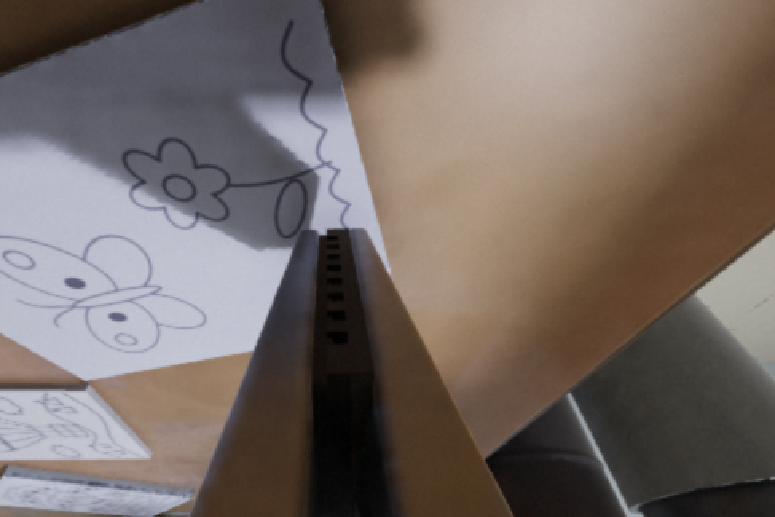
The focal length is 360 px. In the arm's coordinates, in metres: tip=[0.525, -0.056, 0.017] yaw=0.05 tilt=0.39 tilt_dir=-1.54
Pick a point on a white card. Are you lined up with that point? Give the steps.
White card: pixel (168, 125)
Spot straight below the gripper: (333, 223)
Offset right in the picture ≈ -0.030 m
Offset up in the picture ≈ 0.024 m
Picture right, in the arm's axes = (cos(yaw), sin(yaw)) = (cos(0.05), sin(0.05)) = (0.999, 0.050)
Picture up, in the arm's axes = (-sin(yaw), cos(yaw)) = (-0.050, 0.999)
Move = offset right · picture right + offset up · picture up = -0.030 · (0.999, 0.050) + 0.024 · (-0.050, 0.999) = (-0.031, 0.022) m
New position = tip + move = (0.525, -0.056) + (-0.031, 0.022) = (0.494, -0.034) m
Length of the move = √((-0.031)² + 0.022²) = 0.038 m
Lined up (within 0.02 m)? 0.038 ≥ 0.02, so no
